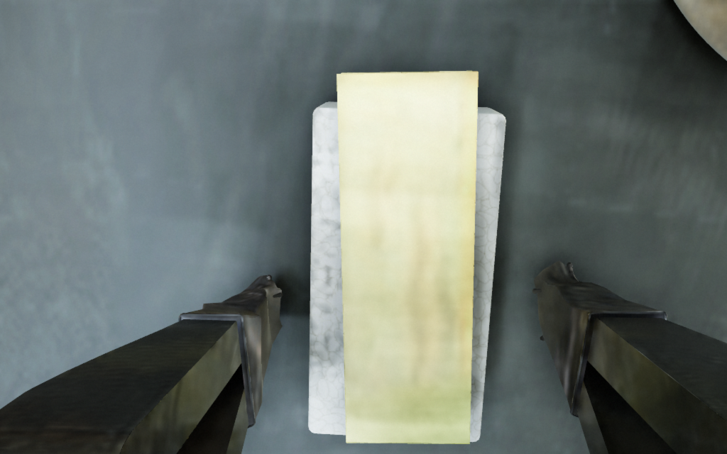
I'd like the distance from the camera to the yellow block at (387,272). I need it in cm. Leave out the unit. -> 12.8
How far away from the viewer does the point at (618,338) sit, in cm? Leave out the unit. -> 11.0
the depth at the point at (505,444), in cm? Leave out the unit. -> 16.8
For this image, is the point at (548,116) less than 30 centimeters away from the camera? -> Yes.
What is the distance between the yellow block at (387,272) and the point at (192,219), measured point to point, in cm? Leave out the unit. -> 5.5
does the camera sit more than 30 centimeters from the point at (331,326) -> No.
